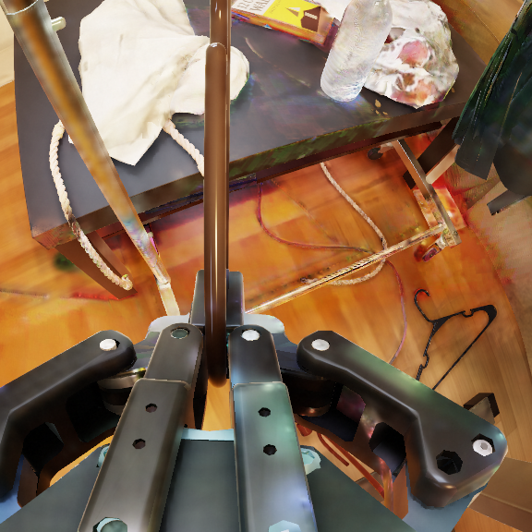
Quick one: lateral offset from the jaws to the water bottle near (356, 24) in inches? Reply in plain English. Maybe 6.0 inches right.
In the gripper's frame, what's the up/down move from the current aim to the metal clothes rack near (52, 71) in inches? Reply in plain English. 3.9 inches up in the tool frame.
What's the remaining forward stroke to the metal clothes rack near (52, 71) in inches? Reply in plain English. That'd be 4.0 inches.
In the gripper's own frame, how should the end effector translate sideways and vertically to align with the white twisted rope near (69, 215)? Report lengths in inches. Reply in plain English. Go 7.6 inches left and 2.0 inches down.
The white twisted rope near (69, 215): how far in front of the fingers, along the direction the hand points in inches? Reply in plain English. Around 10.6 inches forward.
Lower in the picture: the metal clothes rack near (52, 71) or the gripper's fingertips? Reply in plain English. In the picture, the gripper's fingertips appear lower than the metal clothes rack near (52, 71).
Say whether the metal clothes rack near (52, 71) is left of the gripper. Yes
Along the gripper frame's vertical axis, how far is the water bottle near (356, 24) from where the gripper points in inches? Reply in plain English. It's 7.0 inches up.
